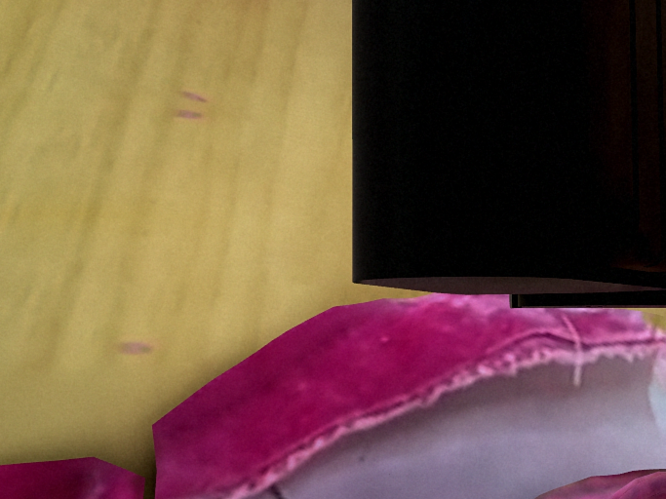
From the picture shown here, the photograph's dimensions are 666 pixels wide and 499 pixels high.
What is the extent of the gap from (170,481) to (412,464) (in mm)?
38

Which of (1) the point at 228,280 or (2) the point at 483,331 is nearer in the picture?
(2) the point at 483,331

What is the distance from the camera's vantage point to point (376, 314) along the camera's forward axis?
180 mm

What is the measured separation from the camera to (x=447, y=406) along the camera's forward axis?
158 millimetres

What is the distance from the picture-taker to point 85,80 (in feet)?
0.74

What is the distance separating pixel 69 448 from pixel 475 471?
6.9cm

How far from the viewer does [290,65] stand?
10.00 inches

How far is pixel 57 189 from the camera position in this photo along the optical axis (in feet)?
0.66

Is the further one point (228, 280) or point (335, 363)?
point (228, 280)

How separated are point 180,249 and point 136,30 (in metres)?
0.07

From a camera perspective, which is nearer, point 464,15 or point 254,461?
point 464,15

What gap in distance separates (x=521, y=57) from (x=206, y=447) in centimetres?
12.2

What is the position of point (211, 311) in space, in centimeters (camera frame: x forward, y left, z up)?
(19.4, 2.4, -1.2)

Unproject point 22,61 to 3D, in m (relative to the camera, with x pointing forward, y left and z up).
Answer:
(0.222, 0.071, 0.043)

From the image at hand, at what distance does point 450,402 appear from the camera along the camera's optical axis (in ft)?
0.52

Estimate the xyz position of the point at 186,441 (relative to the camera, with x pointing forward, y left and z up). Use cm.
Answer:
(15.6, 2.4, -3.1)

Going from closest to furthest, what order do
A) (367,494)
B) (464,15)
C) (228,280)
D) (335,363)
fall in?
(464,15), (367,494), (335,363), (228,280)

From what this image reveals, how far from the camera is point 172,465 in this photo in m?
0.15

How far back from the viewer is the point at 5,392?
16.8 cm

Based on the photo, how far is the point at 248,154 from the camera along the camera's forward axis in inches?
8.93

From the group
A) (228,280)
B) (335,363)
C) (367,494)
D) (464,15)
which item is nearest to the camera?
(464,15)

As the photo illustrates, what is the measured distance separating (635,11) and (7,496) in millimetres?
133

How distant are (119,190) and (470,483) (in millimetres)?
100
